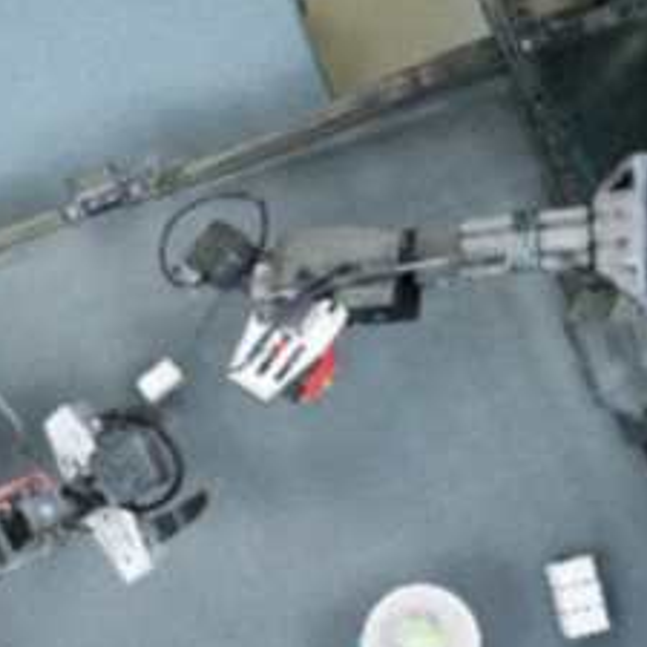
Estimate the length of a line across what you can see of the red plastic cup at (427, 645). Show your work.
Real size ≈ 10.2 cm
Edges: (362, 645), (480, 645)
Size in pixels = 480 − 362 = 118 px
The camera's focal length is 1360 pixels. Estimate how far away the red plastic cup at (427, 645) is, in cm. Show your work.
Depth = focal length × real size ÷ size in pixels = 1360 × 10.2 ÷ 118 = 117.6 cm
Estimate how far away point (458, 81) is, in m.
1.363
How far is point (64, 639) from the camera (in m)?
1.252
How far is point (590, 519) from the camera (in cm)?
130.1
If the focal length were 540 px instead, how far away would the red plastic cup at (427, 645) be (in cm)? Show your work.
Depth = focal length × real size ÷ size in pixels = 540 × 10.2 ÷ 118 = 46.7 cm
